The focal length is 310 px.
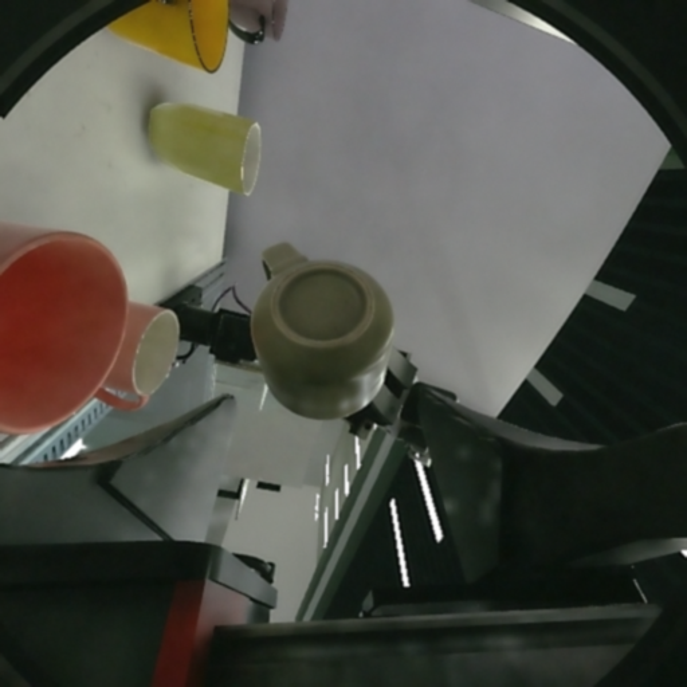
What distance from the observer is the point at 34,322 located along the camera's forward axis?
0.168 meters

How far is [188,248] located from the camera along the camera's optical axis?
0.551 meters

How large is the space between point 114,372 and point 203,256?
1.436 feet

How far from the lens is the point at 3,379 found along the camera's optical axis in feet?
0.498

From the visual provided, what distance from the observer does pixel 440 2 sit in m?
0.600

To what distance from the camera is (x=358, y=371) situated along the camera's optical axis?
0.119m

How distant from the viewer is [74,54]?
251mm

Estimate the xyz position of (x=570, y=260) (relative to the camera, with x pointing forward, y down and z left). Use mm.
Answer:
(824, -218, -601)

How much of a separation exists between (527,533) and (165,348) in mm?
343

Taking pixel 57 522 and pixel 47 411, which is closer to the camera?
pixel 57 522

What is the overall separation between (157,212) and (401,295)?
60.4 centimetres

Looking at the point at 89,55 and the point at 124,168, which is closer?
the point at 89,55

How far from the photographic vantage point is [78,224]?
0.296m

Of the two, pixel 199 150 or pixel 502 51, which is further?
pixel 502 51

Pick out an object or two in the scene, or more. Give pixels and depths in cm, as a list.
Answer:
- small olive brown cup [317,376]: 11.6 cm
- light green cup [227,161]: 36.4 cm

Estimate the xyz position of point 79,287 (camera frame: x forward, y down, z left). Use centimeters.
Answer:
(16.8, -3.0, 14.2)

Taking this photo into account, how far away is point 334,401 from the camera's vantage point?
0.440ft
